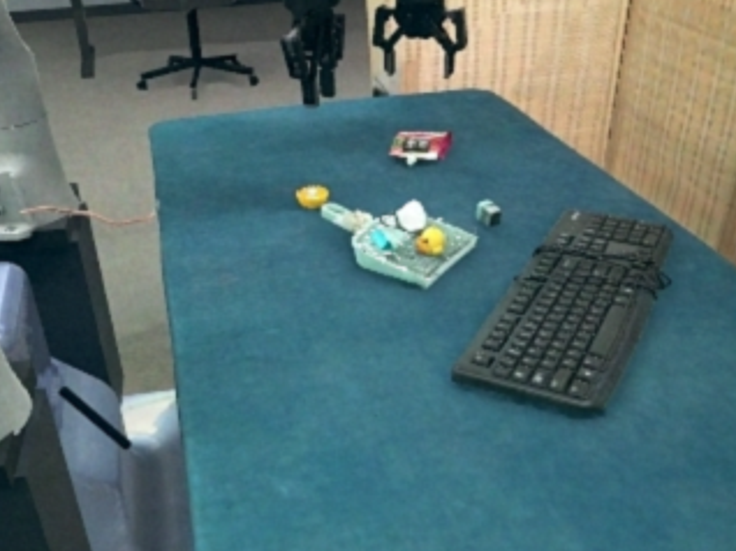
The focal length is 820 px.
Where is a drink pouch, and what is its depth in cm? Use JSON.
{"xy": [415, 140], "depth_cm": 138.1}
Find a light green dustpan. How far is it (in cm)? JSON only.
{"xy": [424, 269], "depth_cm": 102.0}
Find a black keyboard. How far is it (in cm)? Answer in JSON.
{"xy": [600, 267], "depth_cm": 100.4}
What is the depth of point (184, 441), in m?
0.785
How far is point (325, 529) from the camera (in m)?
0.682
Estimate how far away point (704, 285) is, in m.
1.000
